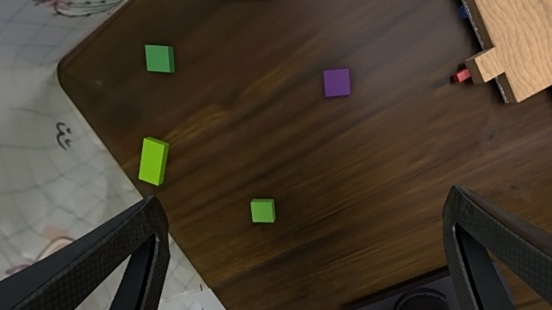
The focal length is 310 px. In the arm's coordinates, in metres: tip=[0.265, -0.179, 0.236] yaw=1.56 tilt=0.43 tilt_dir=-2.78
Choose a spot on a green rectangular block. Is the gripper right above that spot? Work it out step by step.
Green rectangular block: pixel (151, 160)
Where the gripper would land: (339, 116)
Offset right in the picture ≈ -0.234 m
Offset up in the picture ≈ -0.050 m
Picture right, in the arm's axes = (cos(yaw), sin(yaw)) = (cos(1.56), sin(1.56)) = (0.011, 1.000)
Picture up, in the arm's axes = (-sin(yaw), cos(yaw)) = (-1.000, 0.011)
Move = offset right · picture right + offset up · picture up = -0.234 · (0.011, 1.000) + (-0.050) · (-1.000, 0.011) = (0.047, -0.235) m
Goal = tip + move = (0.265, -0.179) + (0.047, -0.235) = (0.312, -0.414) m
Length of the move = √(0.047² + (-0.235)²) = 0.240 m
Lined up (within 0.02 m)? 0.240 ≥ 0.02, so no
